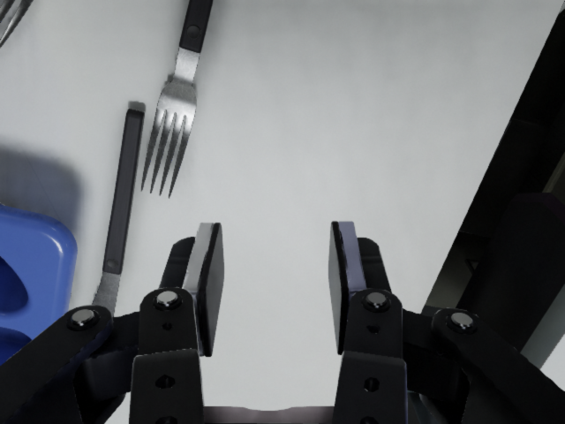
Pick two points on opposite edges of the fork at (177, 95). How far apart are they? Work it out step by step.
Real size: about 2.0 cm
Opposite edges: (160, 92), (196, 100)
Apparent size = sqrt((196 - 160)^2 + (100 - 92)^2) = 37 px
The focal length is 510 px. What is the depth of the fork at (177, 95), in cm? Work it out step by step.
Distance from the camera = focal length * real size / apparent size = 510 * 2.0 / 37 = 27.6 cm
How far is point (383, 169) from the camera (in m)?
0.31
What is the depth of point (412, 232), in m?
0.34
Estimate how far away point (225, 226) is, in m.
0.33
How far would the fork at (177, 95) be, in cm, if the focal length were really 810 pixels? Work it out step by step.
Distance from the camera = focal length * real size / apparent size = 810 * 2.0 / 37 = 43.8 cm
